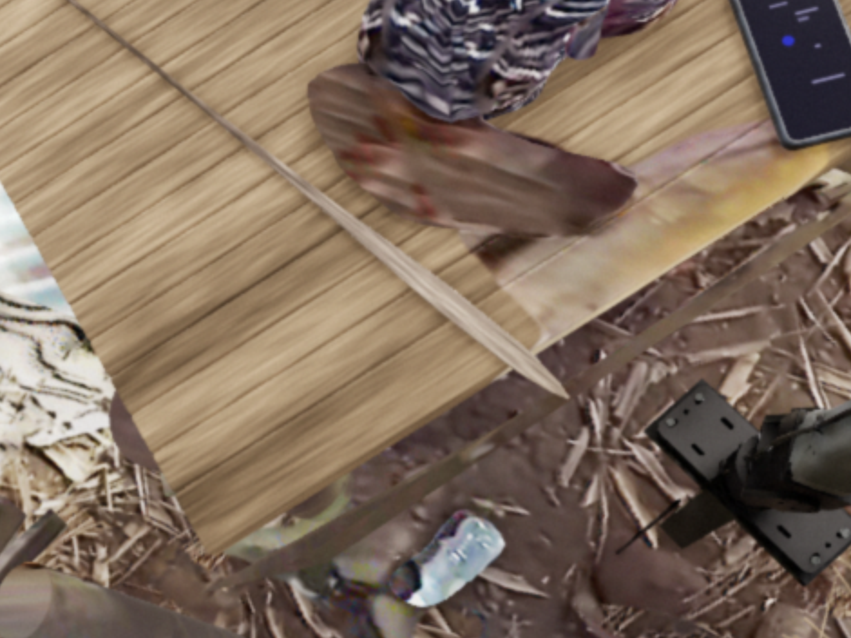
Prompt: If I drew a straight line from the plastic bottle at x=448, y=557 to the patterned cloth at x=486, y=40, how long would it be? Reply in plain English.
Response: 30.4 inches or so.

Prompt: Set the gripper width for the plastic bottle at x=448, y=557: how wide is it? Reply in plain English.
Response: Close to 2.9 inches.

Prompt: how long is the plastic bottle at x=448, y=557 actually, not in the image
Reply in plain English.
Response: About 6.4 inches, I think.

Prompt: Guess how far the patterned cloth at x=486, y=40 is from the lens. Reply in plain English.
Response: It's 33.1 inches away.

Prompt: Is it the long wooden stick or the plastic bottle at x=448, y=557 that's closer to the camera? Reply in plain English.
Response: Pretty sure it's the long wooden stick.

